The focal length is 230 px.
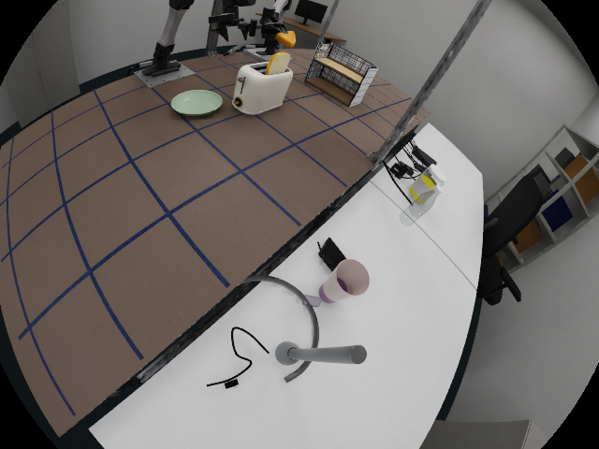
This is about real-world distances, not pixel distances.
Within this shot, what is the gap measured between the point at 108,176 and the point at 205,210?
32.4 centimetres

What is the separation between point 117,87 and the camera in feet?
2.20

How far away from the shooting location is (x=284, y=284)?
1.798ft

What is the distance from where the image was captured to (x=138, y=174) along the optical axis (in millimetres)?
499

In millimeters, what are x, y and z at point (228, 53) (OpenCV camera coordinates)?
(-434, -1048, 1073)

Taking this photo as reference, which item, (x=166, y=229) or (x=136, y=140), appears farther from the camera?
(x=136, y=140)

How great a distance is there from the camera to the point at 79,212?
1.258ft

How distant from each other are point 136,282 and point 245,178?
38.4cm

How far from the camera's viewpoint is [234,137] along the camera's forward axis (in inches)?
26.71

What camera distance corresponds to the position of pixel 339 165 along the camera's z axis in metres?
0.76

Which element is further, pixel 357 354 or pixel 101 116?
pixel 101 116

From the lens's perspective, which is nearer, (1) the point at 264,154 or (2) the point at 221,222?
(2) the point at 221,222

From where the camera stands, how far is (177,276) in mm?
411

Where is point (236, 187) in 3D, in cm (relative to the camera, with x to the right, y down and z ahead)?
(-16.5, -9.7, 57.4)

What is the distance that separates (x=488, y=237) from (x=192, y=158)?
1616 mm

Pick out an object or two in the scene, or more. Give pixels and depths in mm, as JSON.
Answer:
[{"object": "wire rack", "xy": [331, 63], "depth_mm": 1023}, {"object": "clear bottle", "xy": [424, 199], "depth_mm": 713}, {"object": "white toaster", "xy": [254, 97], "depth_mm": 698}, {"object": "cup", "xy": [344, 283], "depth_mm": 569}, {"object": "light green plate", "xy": [190, 99], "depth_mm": 725}, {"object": "bread slice", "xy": [275, 64], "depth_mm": 659}]

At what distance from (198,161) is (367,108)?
1.00 m

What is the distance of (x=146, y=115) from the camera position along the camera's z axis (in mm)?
622
